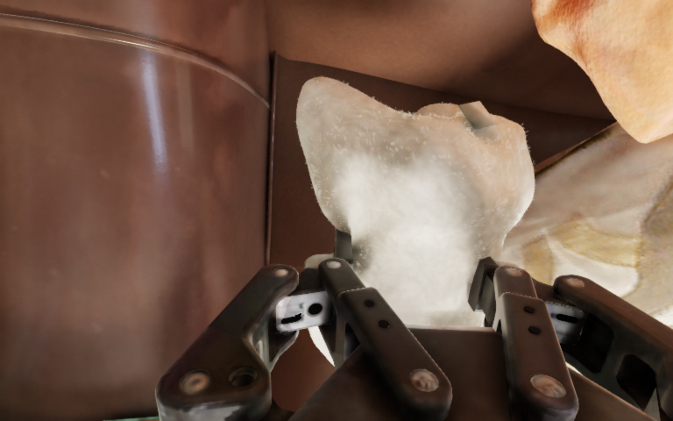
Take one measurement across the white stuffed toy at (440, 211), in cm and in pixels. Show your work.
Real size: about 8.5 cm
Opposite edges: (314, 191), (518, 224)
Apparent size = sqrt((518 - 314)^2 + (224 - 191)^2) = 207 px
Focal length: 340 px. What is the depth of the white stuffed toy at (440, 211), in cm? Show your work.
Depth = focal length * real size / apparent size = 340 * 8.5 / 207 = 14.0 cm
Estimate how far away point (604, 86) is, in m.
0.152
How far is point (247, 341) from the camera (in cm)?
8.5
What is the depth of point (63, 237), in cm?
15.8
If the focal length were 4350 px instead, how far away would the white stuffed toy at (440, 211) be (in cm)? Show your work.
Depth = focal length * real size / apparent size = 4350 * 8.5 / 207 = 178.6 cm
